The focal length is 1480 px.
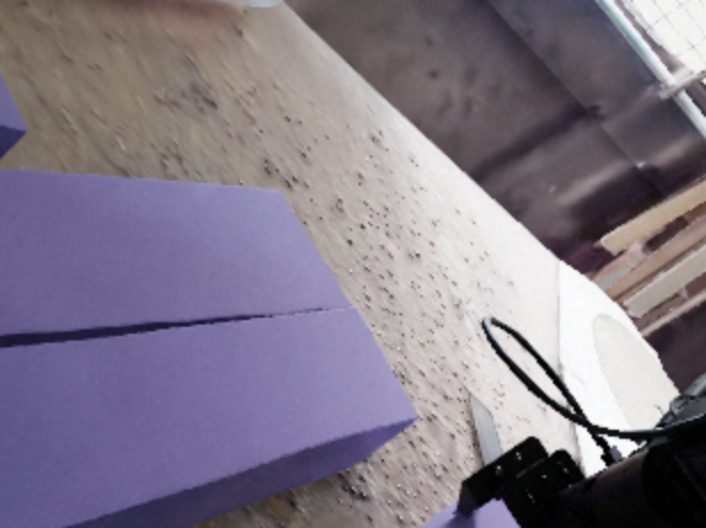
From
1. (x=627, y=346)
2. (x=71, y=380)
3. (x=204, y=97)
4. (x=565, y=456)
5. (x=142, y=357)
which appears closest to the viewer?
(x=71, y=380)

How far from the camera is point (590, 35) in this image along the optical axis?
2.209 meters

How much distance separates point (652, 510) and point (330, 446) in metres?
0.222

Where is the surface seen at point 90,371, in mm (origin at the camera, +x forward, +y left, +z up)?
(786, 141, -58)

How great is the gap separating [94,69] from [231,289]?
25.5cm

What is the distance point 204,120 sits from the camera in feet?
4.136

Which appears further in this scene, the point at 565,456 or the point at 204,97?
the point at 204,97

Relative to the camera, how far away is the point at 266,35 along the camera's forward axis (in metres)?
1.508

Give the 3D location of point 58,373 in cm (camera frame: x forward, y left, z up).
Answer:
(76.1, 15.4, -5.7)

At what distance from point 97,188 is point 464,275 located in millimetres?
754

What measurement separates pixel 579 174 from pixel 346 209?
1.080m

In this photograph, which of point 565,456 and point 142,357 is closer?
point 142,357

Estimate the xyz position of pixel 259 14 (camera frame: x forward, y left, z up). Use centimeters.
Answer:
(152.6, 9.6, 25.4)

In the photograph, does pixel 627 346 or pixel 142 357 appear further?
pixel 627 346

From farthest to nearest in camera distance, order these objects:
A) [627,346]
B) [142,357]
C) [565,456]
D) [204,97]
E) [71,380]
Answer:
[627,346], [204,97], [565,456], [142,357], [71,380]

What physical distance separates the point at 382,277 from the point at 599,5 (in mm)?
892

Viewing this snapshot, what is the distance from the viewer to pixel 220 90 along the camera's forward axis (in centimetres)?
132.7

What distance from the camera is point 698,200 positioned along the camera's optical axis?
229.4 centimetres

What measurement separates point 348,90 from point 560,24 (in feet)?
2.139

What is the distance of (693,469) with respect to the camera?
840 millimetres

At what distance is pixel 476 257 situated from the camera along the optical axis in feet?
5.492

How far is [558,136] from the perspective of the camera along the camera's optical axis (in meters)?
2.374

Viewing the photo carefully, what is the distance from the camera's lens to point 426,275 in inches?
59.25
